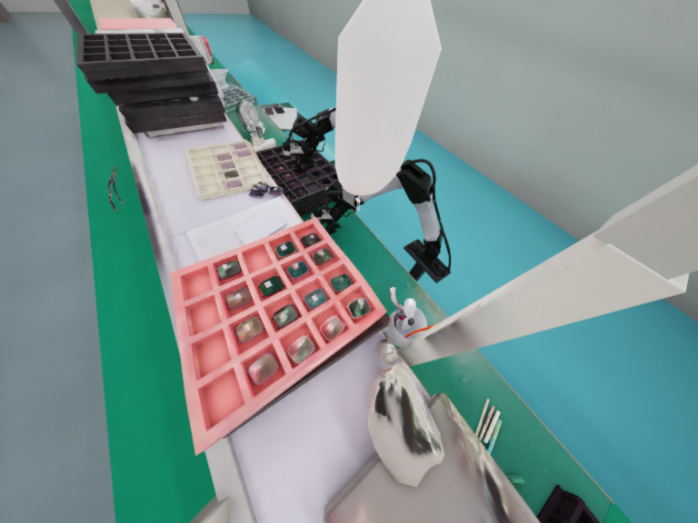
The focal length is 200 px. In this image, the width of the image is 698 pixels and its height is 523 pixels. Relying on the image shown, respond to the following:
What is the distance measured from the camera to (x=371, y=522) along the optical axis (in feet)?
1.008

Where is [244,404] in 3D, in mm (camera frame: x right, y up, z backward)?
(-165, -225, -320)

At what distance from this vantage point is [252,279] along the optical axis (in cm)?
43.9

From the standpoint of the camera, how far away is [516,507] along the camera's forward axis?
33.2 centimetres

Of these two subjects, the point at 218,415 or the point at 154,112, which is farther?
the point at 154,112

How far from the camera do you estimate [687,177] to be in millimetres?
108

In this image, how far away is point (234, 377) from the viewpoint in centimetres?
35.2

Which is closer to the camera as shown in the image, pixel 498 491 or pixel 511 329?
pixel 511 329

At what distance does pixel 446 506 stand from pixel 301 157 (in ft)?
3.797

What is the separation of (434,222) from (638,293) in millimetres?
680

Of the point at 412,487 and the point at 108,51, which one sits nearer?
the point at 412,487

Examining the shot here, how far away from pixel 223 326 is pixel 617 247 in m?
0.492

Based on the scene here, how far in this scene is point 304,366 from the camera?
1.169 ft

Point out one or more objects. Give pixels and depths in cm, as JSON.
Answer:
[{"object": "crumpled silvery bag", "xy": [398, 446], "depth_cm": 31.6}, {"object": "long white beam", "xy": [544, 290], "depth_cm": 17.4}, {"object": "beige parts tray", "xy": [213, 188], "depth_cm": 71.6}, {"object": "black foam watch tray", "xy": [312, 186], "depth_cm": 101.9}, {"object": "stacked black foam trays", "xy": [147, 56], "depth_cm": 71.1}]

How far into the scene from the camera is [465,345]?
29.0cm

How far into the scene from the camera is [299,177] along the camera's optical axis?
1032 mm

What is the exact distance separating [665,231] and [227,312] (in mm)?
525

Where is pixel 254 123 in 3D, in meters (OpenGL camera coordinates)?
(-0.596, 0.872, -1.290)
